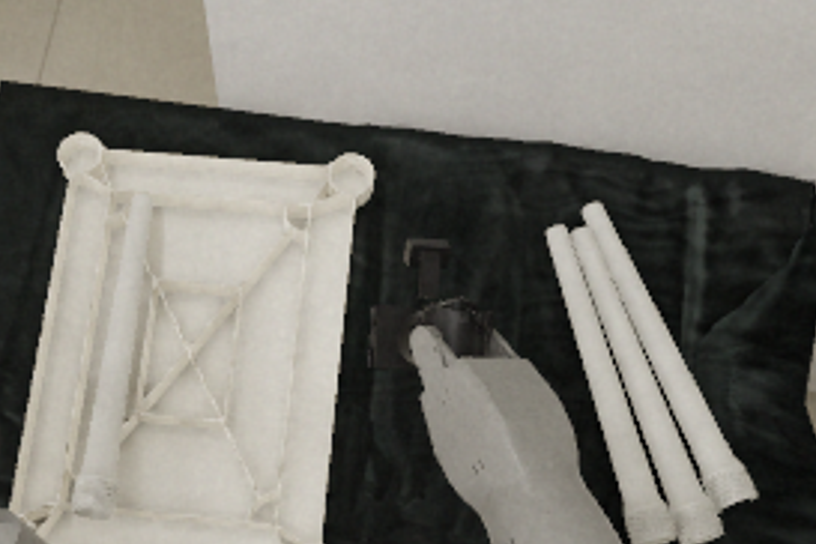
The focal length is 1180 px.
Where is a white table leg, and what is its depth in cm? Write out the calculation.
Position in the image: (635, 369)
Edges: (578, 227), (704, 543)
Apparent size = √((704 − 578)² + (543 − 227)²) = 340 px
Physical size ≈ 42.6 cm
Distance = focal length × physical size / apparent size = 1180 × 42.6 / 340 = 147.8 cm
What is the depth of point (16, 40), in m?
2.548
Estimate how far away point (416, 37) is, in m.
1.402
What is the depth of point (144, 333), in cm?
151.7
